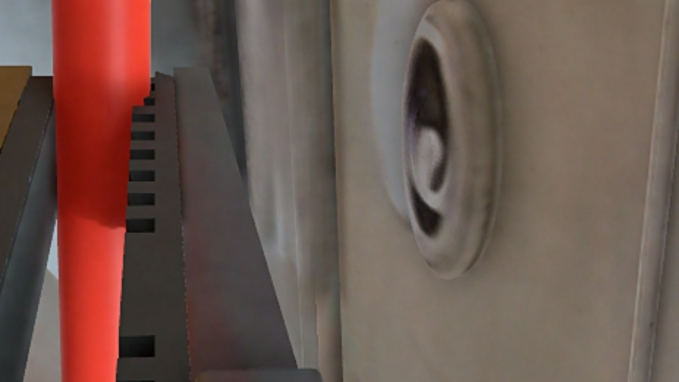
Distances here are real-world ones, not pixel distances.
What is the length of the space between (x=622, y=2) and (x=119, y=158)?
0.830 feet

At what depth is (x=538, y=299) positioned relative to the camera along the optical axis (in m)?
0.38

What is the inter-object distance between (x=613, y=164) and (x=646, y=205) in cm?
1.7

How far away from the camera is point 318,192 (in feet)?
1.58

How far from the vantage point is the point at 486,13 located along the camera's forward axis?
0.35 m

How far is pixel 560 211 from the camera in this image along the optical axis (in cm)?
35.7

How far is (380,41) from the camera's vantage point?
16.15 inches

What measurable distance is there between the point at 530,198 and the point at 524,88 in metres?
0.04

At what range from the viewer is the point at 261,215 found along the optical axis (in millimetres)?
507

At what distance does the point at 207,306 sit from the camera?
5.6cm

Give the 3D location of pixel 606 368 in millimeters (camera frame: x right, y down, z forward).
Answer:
(96, 63, 363)

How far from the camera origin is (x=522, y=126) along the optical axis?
1.177 feet

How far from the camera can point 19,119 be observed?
0.08 meters

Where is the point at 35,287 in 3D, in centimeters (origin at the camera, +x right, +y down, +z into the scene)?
(-2.3, 0.8, 7.3)

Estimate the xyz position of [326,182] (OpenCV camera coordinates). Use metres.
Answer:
(-0.007, -0.005, 0.483)
